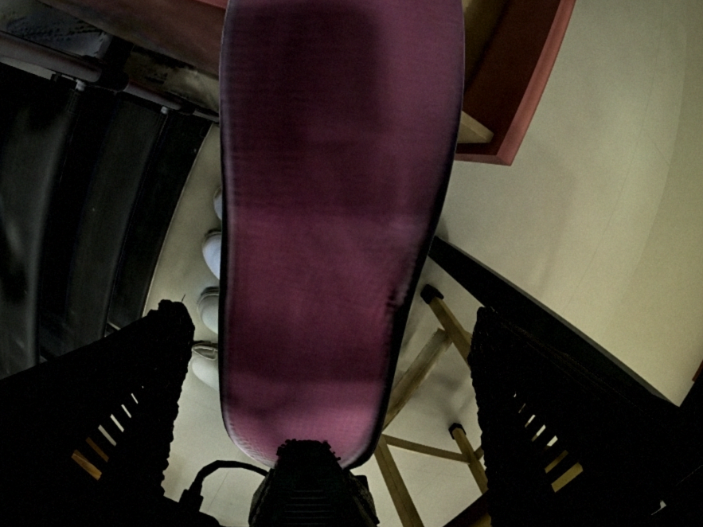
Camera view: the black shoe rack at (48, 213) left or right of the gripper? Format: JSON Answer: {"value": "left"}
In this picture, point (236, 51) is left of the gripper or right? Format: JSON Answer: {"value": "left"}
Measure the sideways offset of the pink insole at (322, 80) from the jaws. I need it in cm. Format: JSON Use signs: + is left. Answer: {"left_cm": 0.3}
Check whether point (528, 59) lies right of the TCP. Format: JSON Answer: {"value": true}
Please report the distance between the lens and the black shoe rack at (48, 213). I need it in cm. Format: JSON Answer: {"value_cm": 23.4}
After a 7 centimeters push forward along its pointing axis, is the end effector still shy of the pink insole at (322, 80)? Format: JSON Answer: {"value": false}
